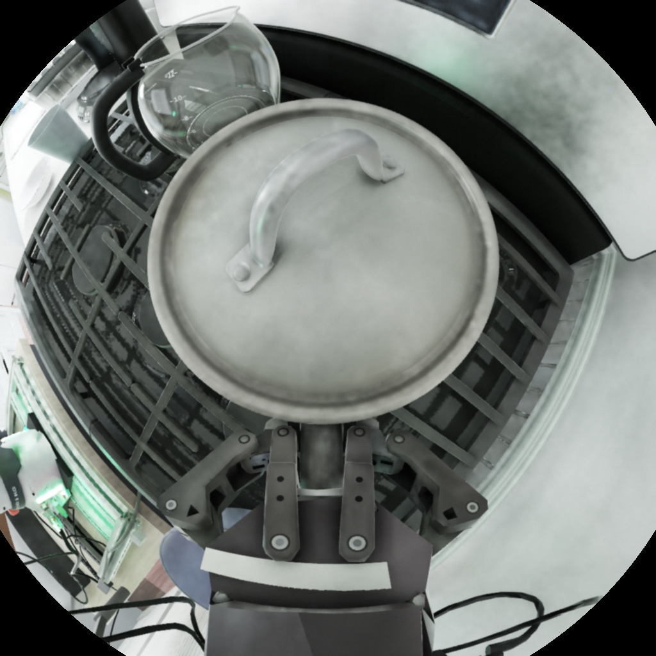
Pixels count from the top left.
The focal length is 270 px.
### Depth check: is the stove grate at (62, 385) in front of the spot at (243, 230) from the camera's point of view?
Nope

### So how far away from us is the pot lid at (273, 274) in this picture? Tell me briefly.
I'd estimate 4.4 inches.

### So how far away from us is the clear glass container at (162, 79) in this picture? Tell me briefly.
Depth: 4.3 inches.

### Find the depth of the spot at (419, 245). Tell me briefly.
4.6 inches.

